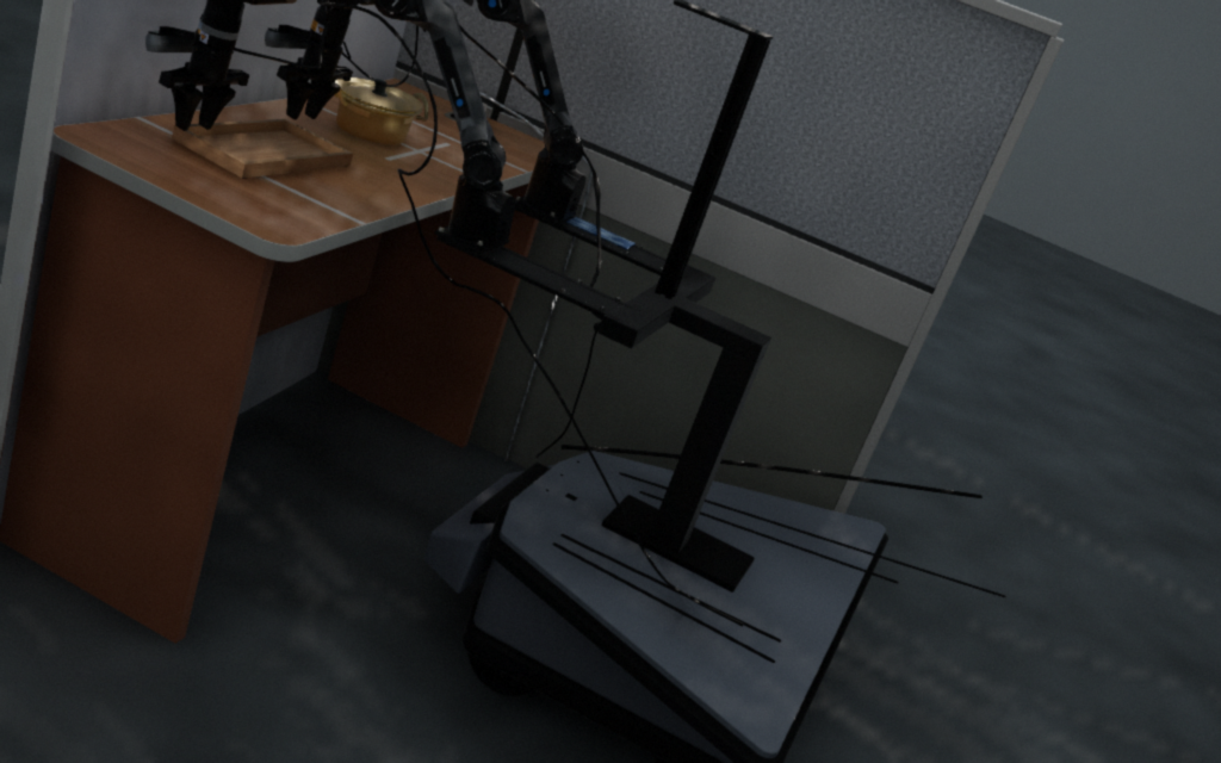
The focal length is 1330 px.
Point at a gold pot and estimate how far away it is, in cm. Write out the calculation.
Location: (354, 122)
Endpoints: (336, 115), (426, 120)
Apparent span = √((426 − 336)² + (120 − 115)²) = 90 px
Real span ≈ 16.7 cm
Depth = focal length × real span / apparent span = 1330 × 16.7 / 90 = 246.8 cm
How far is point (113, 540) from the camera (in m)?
2.180
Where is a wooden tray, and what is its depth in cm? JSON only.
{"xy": [253, 143], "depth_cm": 220.8}
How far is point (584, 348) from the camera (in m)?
2.974
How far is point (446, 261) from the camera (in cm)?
298.2
